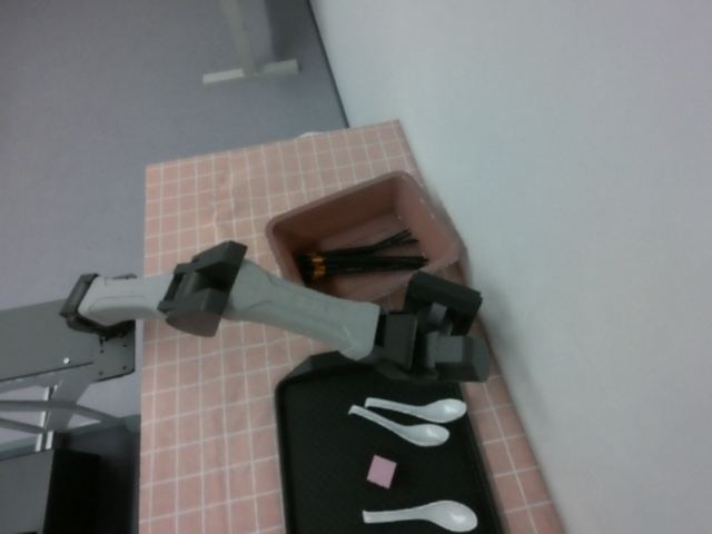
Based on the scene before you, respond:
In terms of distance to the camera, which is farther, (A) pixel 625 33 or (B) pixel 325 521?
(B) pixel 325 521

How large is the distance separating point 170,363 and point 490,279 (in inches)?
22.24

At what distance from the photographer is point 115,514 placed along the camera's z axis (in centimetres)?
97.8

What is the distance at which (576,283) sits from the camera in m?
0.435

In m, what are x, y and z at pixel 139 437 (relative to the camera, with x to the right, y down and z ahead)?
(-0.544, 0.429, 1.058)

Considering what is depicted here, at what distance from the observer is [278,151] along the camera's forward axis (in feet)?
3.209

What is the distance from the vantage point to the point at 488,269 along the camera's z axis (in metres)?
0.662

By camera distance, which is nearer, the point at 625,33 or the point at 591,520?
the point at 625,33

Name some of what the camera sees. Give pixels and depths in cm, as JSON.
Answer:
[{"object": "pink cube", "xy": [386, 466], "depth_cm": 61.3}, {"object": "white spoon", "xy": [448, 407], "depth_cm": 67.2}, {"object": "pink box", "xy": [332, 225], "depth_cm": 83.3}]

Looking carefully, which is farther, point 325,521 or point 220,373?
point 220,373

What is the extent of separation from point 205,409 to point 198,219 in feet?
1.306

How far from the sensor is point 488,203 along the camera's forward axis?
0.606m

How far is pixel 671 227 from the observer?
0.997 feet

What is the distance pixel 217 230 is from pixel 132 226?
115.3cm

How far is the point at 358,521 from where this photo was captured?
611mm

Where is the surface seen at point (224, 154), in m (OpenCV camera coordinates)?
(-0.308, -0.264, 0.983)

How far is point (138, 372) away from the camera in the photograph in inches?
58.89

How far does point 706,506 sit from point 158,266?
864mm
